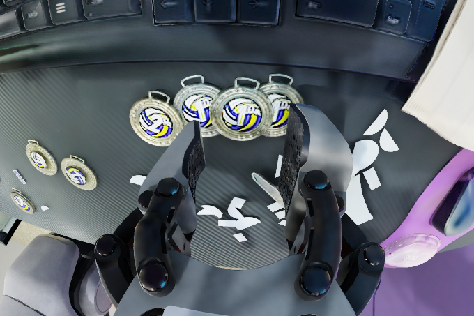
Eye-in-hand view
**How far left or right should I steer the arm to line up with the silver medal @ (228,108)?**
Left 0.008 m.

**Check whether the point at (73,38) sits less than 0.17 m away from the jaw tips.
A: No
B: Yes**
B

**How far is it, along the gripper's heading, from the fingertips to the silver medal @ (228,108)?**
0.010 m.

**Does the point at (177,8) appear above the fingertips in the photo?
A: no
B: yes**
B

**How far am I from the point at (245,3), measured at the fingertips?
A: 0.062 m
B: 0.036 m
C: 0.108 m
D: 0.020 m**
A

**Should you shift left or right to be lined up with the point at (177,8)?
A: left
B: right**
A

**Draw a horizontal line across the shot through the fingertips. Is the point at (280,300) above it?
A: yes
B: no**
B

